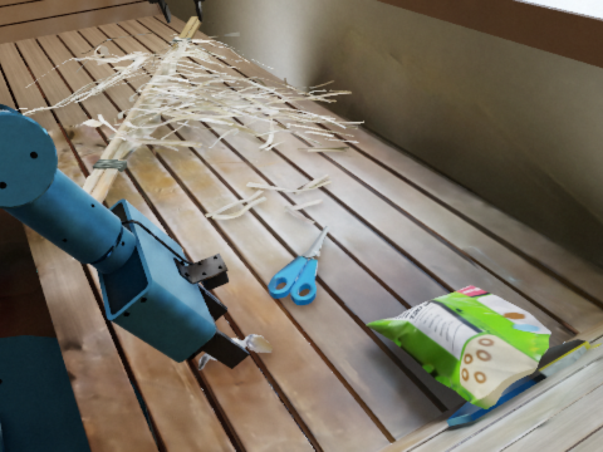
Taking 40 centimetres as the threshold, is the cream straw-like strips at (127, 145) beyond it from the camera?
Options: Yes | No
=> Yes
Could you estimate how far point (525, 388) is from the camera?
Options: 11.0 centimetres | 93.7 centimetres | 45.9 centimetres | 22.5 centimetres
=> 45.9 centimetres
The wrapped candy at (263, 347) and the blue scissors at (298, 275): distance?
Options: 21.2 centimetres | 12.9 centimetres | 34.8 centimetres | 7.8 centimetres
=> 12.9 centimetres
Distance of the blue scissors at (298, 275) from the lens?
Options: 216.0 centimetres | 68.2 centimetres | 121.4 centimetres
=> 68.2 centimetres
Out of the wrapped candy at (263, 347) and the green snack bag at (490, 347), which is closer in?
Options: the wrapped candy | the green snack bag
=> the green snack bag
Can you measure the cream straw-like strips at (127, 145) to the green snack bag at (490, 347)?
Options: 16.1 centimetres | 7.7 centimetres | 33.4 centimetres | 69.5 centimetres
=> 69.5 centimetres
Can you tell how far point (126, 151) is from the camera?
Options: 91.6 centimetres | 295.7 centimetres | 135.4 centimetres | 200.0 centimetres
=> 91.6 centimetres
